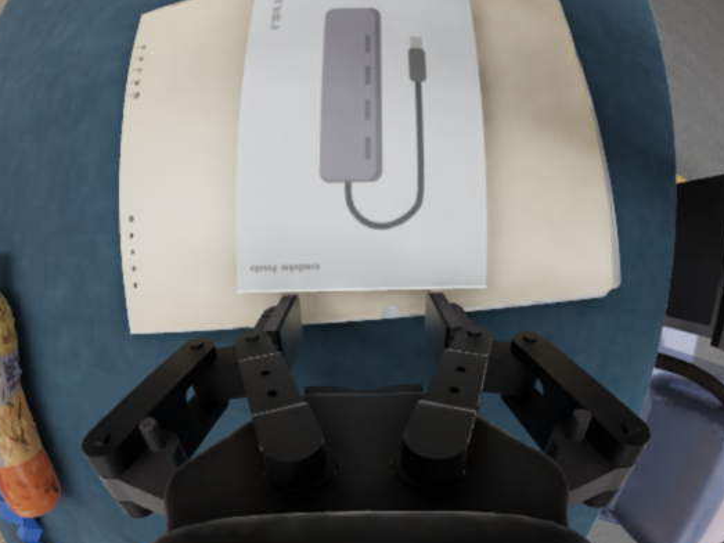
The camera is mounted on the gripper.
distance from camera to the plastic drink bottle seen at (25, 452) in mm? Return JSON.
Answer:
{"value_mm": 148}
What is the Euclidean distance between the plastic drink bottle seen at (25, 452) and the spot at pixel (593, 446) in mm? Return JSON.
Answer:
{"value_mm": 338}
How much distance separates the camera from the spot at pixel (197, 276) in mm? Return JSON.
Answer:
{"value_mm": 170}
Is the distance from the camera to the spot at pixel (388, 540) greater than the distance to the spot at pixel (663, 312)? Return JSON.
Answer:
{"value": false}
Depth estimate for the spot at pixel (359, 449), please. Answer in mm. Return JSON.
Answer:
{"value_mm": 65}
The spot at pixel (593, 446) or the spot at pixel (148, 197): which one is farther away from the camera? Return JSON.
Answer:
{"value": "spot at pixel (148, 197)"}
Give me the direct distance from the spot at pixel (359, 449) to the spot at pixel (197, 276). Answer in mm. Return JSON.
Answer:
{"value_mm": 140}
